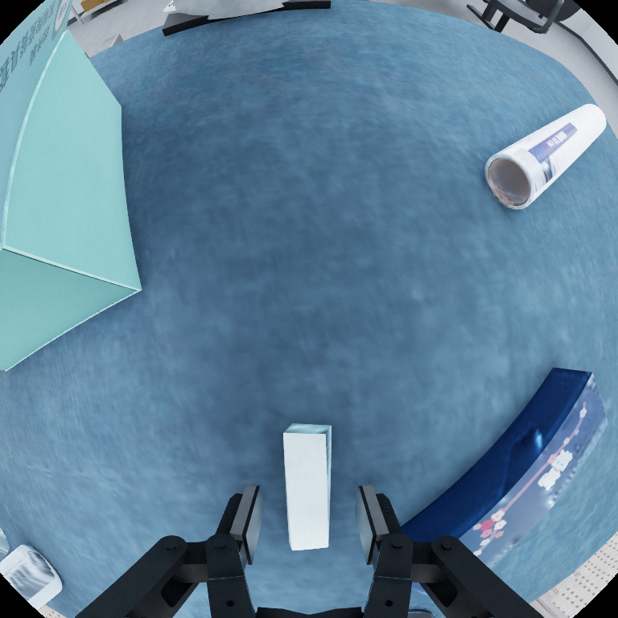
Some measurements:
wrist cam up-down from the gripper axis to the surface at (241, 12): Up 37.4 cm
Tool tip up/down in camera frame to the surface at (220, 17): Up
planar fingertip move to the surface at (286, 445): Left 1.1 cm / up 3.1 cm
the surface at (286, 445) axial distance ahead of gripper: 0.9 cm
